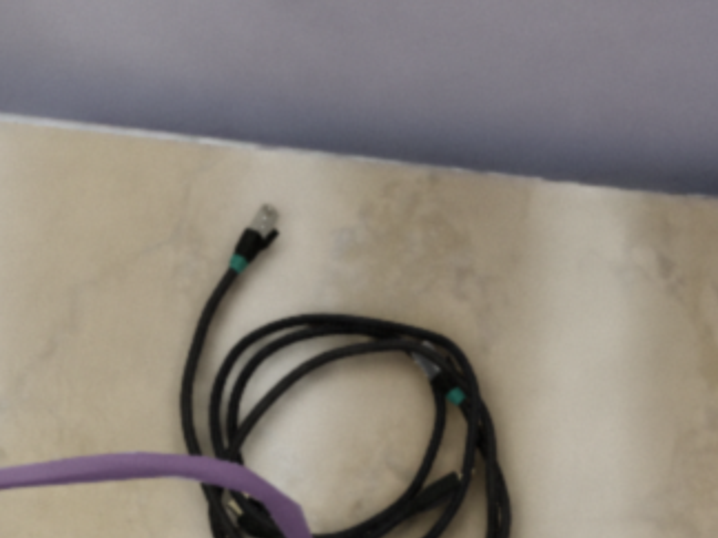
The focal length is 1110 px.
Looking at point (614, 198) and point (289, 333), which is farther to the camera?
point (614, 198)

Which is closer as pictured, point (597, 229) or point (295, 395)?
point (295, 395)

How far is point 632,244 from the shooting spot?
0.713 meters

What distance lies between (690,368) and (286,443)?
25.3 cm

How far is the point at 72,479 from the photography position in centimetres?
24.0

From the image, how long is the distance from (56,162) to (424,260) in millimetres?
238

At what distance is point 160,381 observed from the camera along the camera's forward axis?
664 mm

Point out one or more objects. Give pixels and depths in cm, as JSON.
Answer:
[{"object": "coiled black cable", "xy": [499, 494], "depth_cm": 62.9}]

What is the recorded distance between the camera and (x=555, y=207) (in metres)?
0.723

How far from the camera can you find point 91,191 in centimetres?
71.6

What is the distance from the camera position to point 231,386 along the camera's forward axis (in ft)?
2.179

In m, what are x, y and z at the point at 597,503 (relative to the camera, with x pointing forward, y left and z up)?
(0.639, -0.140, -0.139)

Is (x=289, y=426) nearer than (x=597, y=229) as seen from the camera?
Yes

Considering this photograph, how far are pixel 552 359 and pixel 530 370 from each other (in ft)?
0.053

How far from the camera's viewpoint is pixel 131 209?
0.712 m

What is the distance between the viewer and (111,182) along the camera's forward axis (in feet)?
2.360

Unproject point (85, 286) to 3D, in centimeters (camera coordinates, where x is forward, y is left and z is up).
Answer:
(68.9, 16.3, -1.1)

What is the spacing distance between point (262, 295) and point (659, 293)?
0.251 metres
